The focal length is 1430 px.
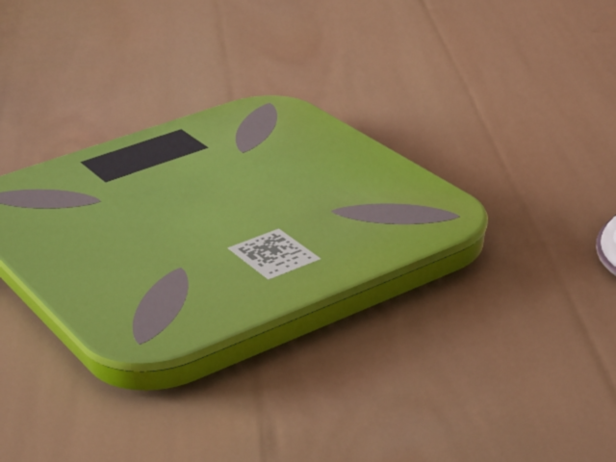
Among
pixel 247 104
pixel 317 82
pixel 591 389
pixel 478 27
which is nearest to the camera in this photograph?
pixel 591 389

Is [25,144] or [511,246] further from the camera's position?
[25,144]

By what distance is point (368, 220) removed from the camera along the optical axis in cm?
82.3

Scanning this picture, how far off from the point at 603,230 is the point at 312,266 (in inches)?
7.00

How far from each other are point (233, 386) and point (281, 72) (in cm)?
40.5

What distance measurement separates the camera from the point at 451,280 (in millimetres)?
809

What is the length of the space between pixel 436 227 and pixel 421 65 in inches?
11.59

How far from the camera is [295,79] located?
107.2 centimetres

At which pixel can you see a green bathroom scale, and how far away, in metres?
(292, 189), 0.863 metres

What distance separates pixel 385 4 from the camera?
1196mm

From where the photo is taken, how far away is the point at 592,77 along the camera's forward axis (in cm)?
103.9

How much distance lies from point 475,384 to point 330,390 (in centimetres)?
7.4

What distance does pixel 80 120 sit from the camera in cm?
103.1

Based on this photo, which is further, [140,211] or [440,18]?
[440,18]

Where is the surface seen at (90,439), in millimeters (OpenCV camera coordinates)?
(-107, 102, 701)

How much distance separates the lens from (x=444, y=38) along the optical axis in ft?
3.680

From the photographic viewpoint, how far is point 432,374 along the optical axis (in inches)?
28.77

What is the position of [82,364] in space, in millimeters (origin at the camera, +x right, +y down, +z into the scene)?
(-120, 71, 759)
